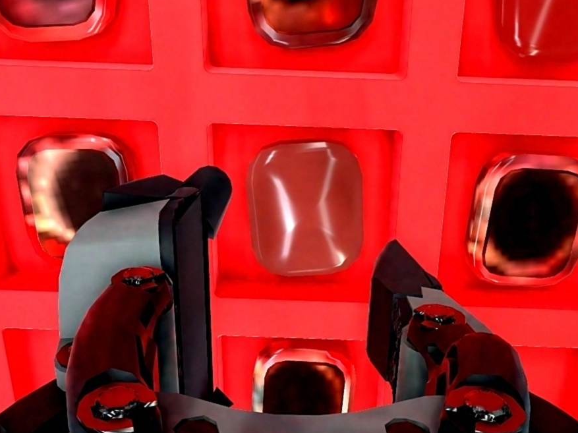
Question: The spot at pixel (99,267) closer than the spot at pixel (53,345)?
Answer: yep

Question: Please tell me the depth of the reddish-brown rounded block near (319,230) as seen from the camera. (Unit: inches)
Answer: 6.8 inches

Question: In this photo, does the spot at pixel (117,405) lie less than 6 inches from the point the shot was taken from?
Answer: yep

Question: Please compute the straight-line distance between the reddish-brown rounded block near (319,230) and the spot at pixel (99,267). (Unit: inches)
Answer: 3.1 inches

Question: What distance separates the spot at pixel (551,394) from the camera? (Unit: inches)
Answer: 8.0 inches

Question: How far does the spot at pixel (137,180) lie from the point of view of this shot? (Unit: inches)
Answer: 4.7 inches

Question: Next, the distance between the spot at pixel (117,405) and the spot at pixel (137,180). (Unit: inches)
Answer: 2.4 inches

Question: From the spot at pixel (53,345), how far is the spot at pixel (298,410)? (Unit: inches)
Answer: 3.2 inches

